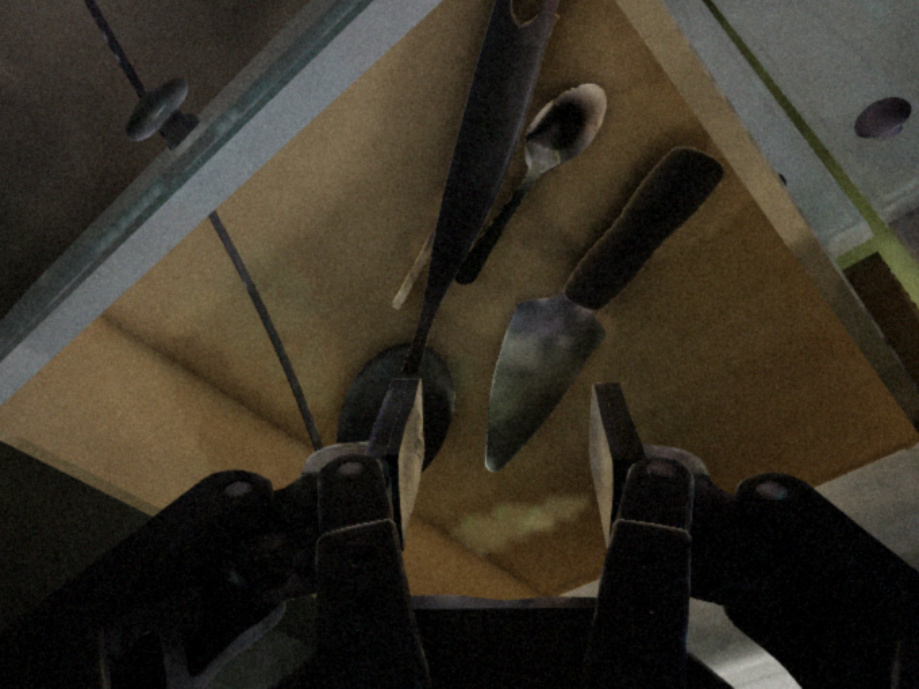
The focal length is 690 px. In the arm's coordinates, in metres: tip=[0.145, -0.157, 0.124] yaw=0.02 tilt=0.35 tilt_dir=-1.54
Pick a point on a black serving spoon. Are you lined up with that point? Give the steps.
Black serving spoon: pixel (493, 73)
Going straight down, the gripper lands at: (508, 124)
Gap right in the image ≈ -0.006 m
Gap up in the image ≈ 0.021 m
Image right, in the arm's axes = (cos(yaw), sin(yaw)) = (cos(0.02), sin(0.02)) = (1.000, 0.020)
Image up, in the arm's axes = (-sin(yaw), cos(yaw)) = (-0.020, 1.000)
Move = gap right * image right + gap up * image up = -0.006 * (1.000, 0.020) + 0.021 * (-0.020, 1.000) = (-0.006, 0.021) m
New position = tip + move = (0.145, -0.157) + (-0.006, 0.021) = (0.139, -0.136) m
Length of the move = sqrt((-0.006)^2 + 0.021^2) = 0.022 m
Lined up (within 0.02 m)? 0.022 >= 0.02, so no
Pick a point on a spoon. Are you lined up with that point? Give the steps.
Spoon: pixel (543, 135)
Going straight down, the gripper lands at: (508, 124)
Gap right in the image ≈ 0.018 m
Gap up in the image ≈ -0.018 m
Image right, in the arm's axes = (cos(yaw), sin(yaw)) = (cos(0.02), sin(0.02)) = (1.000, 0.020)
Image up, in the arm's axes = (-sin(yaw), cos(yaw)) = (-0.020, 1.000)
Move = gap right * image right + gap up * image up = 0.018 * (1.000, 0.020) + (-0.018) * (-0.020, 1.000) = (0.018, -0.018) m
New position = tip + move = (0.145, -0.157) + (0.018, -0.018) = (0.163, -0.175) m
Length of the move = sqrt(0.018^2 + (-0.018)^2) = 0.025 m
Lined up (within 0.02 m)? 0.025 >= 0.02, so no
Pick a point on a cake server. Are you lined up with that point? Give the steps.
Cake server: pixel (530, 364)
Going straight down, the gripper lands at: (508, 124)
Gap right in the image ≈ 0.013 m
Gap up in the image ≈ -0.158 m
Image right, in the arm's axes = (cos(yaw), sin(yaw)) = (cos(0.02), sin(0.02)) = (1.000, 0.020)
Image up, in the arm's axes = (-sin(yaw), cos(yaw)) = (-0.020, 1.000)
Move = gap right * image right + gap up * image up = 0.013 * (1.000, 0.020) + (-0.158) * (-0.020, 1.000) = (0.016, -0.158) m
New position = tip + move = (0.145, -0.157) + (0.016, -0.158) = (0.161, -0.315) m
Length of the move = sqrt(0.016^2 + (-0.158)^2) = 0.159 m
Lined up (within 0.02 m)? 0.159 >= 0.02, so no
